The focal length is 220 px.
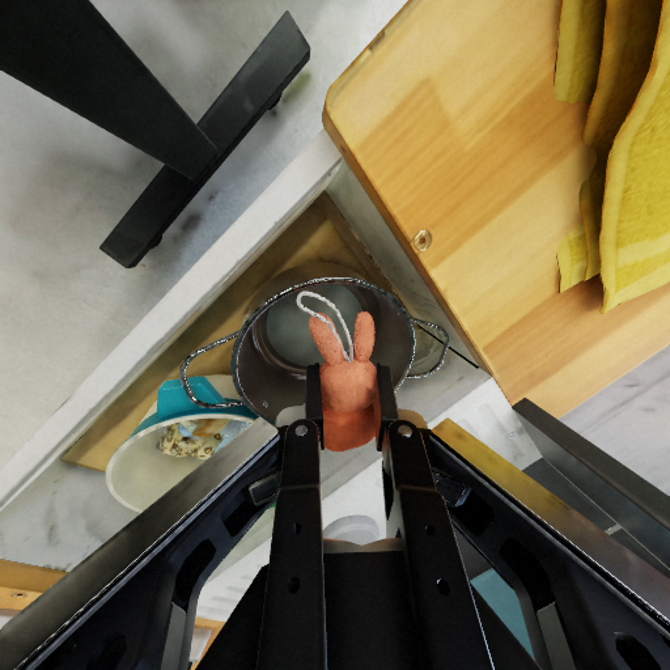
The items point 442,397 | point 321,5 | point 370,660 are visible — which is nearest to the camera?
point 370,660

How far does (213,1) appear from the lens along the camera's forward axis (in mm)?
428

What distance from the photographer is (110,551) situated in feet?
0.163

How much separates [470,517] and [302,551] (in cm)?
6.3

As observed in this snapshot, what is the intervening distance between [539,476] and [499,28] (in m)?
0.271

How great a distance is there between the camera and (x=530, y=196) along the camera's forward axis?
0.332 ft

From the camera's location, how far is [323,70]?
0.492 m

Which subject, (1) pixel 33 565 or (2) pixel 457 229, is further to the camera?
(1) pixel 33 565

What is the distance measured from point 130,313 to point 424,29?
0.814m

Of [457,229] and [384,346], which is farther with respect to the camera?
[384,346]

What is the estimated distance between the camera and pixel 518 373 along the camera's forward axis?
0.146 m

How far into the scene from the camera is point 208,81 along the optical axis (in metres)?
0.469

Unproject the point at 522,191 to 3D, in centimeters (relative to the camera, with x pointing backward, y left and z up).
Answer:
(-10.0, -8.4, 6.4)

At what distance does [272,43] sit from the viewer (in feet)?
1.277

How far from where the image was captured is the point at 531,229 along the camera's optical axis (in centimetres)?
10.8

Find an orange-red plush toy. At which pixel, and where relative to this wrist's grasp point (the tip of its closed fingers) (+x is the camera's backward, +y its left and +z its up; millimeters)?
(340, 419), offset (13, 4, -18)

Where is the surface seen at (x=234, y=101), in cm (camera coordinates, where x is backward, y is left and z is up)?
(-41.0, 18.5, 43.1)

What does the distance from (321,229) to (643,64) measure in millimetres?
148
